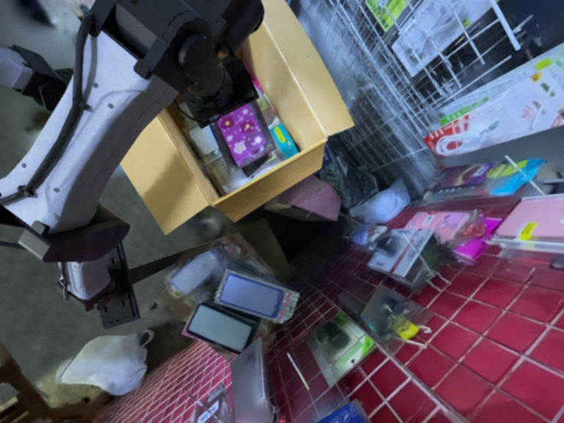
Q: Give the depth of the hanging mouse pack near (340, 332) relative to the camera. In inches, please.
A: 20.5
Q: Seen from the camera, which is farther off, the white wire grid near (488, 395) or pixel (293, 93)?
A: pixel (293, 93)
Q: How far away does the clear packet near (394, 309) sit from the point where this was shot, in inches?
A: 18.7
